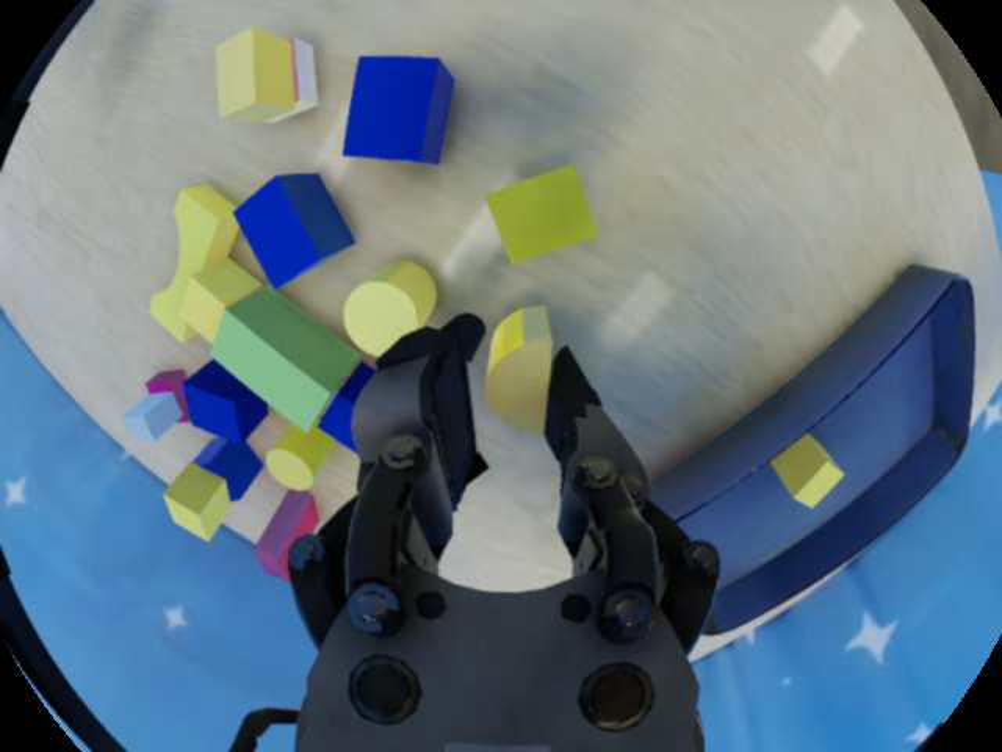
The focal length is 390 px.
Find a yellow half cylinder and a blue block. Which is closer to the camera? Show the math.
Yellow half cylinder: at (511, 400), depth ≈ 12.2 cm
Blue block: at (226, 458), depth ≈ 18.9 cm
Comparison: 12.2 < 18.9
Answer: yellow half cylinder
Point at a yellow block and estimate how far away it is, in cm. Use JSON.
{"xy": [255, 58], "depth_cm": 7.8}
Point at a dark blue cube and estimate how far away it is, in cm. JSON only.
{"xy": [389, 101], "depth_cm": 9.7}
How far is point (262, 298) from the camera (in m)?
0.150
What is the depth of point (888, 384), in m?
0.162
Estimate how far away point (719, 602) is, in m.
0.254
